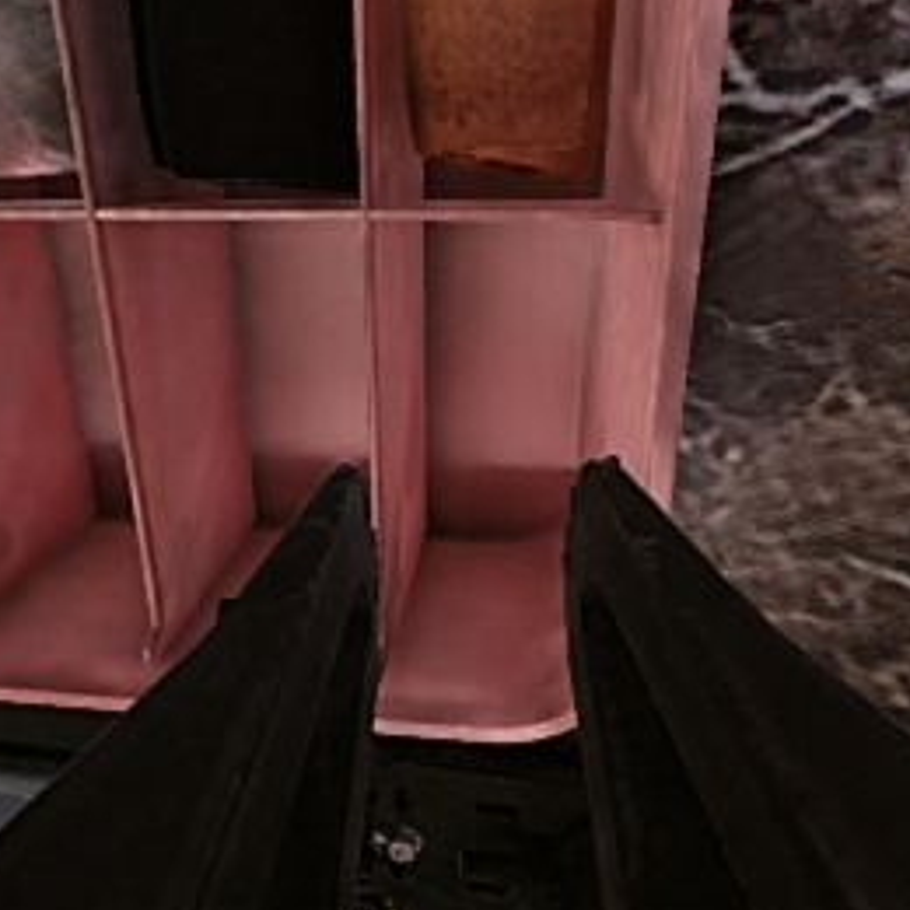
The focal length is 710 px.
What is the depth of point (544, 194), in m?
0.20
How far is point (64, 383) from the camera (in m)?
0.23
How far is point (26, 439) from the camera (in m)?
0.22
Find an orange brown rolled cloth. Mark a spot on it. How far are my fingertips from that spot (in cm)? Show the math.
Where the fingertips would meet: at (471, 500), depth ≈ 9.2 cm
Orange brown rolled cloth: at (509, 19), depth ≈ 13.4 cm
Forward = object depth − fingertip depth = 13.4 − 9.2 = 4.2 cm
Right of the fingertips ≈ 0.9 cm
Down from the fingertips ≈ -8.7 cm
Distance = √(forward² + right² + down²) = √(4.2² + 0.9² + (-8.7)²) = 9.7 cm
